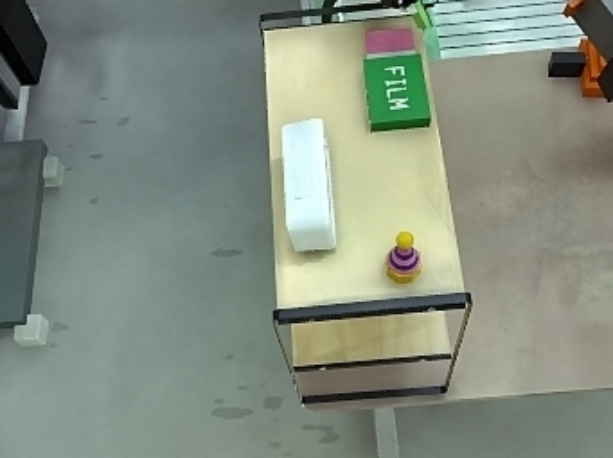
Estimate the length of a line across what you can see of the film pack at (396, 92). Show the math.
Real span ≈ 6.9 cm
Opposite edges: (366, 96), (425, 89)
Span in pixels = √((425 - 366)² + (96 - 89)²) = 59 px
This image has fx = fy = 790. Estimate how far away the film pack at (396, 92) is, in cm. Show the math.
Distance from the camera = focal length × real span / span in pixels = 790 × 6.9 / 59 = 92.4 cm
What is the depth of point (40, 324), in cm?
206.3
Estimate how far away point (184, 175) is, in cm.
233.4
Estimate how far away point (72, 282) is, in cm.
220.2
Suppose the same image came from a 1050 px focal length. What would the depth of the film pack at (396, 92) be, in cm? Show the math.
Distance from the camera = focal length × real span / span in pixels = 1050 × 6.9 / 59 = 122.8 cm
